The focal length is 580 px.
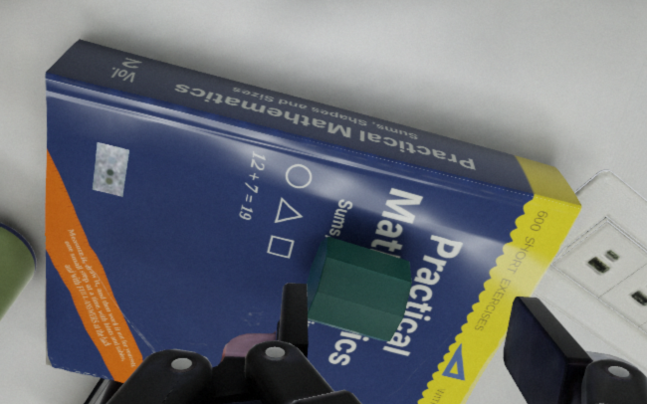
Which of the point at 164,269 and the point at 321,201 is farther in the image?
the point at 164,269

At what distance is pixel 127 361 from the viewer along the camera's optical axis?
0.33 m

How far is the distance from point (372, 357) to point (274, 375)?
0.22 metres

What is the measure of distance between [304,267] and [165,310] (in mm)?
81

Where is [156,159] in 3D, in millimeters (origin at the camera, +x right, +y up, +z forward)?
(-75, 18, 260)

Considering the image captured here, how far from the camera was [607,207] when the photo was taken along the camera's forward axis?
311 mm

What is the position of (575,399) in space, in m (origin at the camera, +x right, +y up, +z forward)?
(0.055, -0.044, 0.127)

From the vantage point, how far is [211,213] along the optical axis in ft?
0.90

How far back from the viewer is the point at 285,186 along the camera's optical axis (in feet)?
0.86

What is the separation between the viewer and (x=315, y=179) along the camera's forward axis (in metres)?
0.26

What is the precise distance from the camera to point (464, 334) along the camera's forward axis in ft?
1.00

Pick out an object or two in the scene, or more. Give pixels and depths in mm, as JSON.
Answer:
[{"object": "dark green block", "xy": [351, 276], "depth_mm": 249}]

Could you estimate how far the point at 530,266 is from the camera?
278mm

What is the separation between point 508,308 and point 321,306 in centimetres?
10.4

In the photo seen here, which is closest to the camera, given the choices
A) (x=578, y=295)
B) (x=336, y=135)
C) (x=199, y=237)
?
(x=336, y=135)

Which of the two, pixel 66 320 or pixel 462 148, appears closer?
pixel 462 148

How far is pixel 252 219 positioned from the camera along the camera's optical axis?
10.77 inches

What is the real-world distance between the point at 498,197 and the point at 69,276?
21.6 cm
